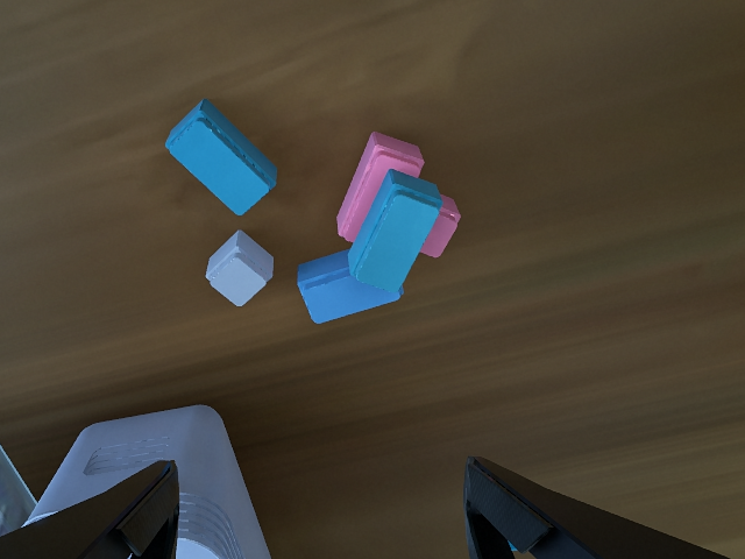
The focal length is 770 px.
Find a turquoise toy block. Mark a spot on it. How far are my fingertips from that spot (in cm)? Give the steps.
Where the fingertips would meet: at (323, 488), depth ≈ 19.0 cm
Turquoise toy block: at (396, 223), depth ≈ 27.2 cm
Forward = object depth − fingertip depth = 27.2 − 19.0 = 8.2 cm
Right of the fingertips ≈ 2.9 cm
Down from the fingertips ≈ -7.2 cm
Distance = √(forward² + right² + down²) = √(8.2² + 2.9² + (-7.2)²) = 11.3 cm
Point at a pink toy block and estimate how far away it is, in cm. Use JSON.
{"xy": [396, 154], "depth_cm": 28.5}
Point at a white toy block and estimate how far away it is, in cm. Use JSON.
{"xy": [232, 278], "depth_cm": 30.6}
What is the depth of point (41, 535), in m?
0.126
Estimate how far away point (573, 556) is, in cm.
12.5
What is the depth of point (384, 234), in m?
0.274
